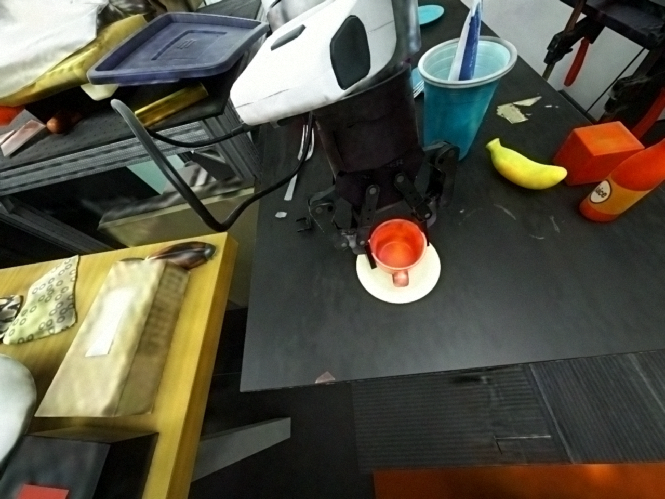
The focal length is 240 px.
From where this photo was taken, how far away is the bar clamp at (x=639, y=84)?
15.6 in.
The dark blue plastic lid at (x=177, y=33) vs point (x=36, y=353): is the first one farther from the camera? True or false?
True.
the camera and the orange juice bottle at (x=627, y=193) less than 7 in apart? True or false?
False.
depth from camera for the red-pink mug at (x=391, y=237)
11.7 in.
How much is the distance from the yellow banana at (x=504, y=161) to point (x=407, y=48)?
9.7 in.
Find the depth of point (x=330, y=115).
6.4 in.
